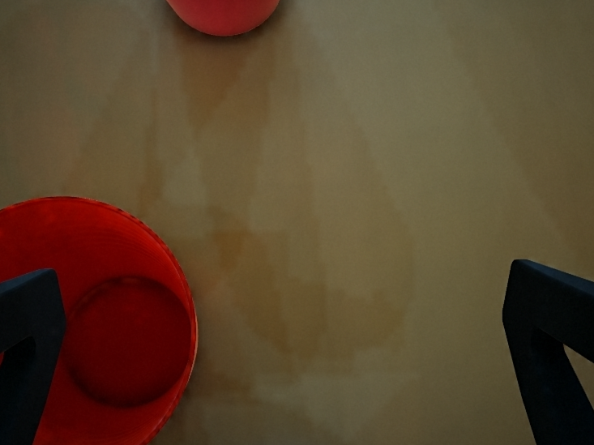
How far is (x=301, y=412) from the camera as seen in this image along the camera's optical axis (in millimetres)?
248

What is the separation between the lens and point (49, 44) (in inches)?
10.90

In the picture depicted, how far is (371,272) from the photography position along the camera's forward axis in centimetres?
26.0

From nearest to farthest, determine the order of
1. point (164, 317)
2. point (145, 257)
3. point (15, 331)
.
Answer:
point (15, 331)
point (145, 257)
point (164, 317)

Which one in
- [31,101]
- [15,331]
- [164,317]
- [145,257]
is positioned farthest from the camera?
[31,101]

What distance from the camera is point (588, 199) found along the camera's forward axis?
26.8 centimetres

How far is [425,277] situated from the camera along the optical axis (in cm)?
26.0

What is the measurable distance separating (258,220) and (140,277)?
53 millimetres

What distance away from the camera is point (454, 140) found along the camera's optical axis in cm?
27.2

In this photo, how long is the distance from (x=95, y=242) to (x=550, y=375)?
15.4 cm

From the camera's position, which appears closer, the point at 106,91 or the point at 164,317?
the point at 164,317

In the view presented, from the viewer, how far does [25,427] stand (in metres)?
0.111

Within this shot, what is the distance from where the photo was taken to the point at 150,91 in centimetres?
27.4

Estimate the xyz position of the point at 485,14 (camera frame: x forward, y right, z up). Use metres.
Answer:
(0.284, 0.085, 0.094)

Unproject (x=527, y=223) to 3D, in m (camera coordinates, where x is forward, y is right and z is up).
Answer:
(0.265, 0.097, 0.000)

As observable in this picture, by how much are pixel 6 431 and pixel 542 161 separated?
0.768 ft

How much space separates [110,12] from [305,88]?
9.4cm

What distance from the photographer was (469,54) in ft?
0.919

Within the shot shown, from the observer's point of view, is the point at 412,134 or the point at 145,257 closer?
the point at 145,257

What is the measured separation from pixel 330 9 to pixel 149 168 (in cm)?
10.8

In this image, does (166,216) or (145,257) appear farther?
(166,216)

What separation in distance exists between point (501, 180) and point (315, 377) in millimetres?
114

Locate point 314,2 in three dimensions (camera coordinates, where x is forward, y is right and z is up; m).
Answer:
(0.284, 0.008, 0.099)
